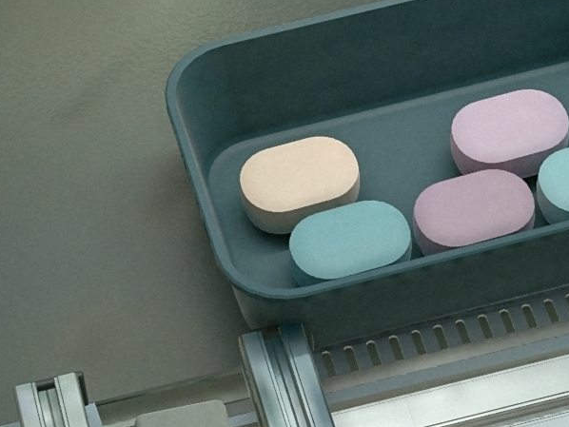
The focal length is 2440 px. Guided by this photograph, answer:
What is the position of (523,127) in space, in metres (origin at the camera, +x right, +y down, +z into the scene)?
(0.117, -0.042, 1.194)

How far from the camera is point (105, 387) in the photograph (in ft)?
3.78

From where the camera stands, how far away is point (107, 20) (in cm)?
128.6

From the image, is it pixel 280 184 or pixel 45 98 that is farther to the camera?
pixel 45 98

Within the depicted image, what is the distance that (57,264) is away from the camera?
119.4 cm

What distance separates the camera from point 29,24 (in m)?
1.29

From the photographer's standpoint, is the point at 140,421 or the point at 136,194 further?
the point at 136,194

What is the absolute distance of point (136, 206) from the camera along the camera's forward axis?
1213 mm

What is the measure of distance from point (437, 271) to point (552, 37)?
7.13 inches

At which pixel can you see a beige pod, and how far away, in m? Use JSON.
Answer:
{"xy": [326, 180], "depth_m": 1.179}

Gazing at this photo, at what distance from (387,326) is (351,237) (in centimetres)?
4.6

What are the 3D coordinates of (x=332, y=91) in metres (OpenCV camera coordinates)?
(0.024, -0.061, 1.224)

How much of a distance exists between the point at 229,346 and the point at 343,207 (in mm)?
86

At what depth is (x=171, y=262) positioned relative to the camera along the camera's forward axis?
1.19 meters

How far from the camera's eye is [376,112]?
4.061 ft

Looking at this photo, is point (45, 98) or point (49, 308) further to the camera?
point (45, 98)

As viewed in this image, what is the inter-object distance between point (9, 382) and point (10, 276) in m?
0.06

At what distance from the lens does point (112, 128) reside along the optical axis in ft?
4.08
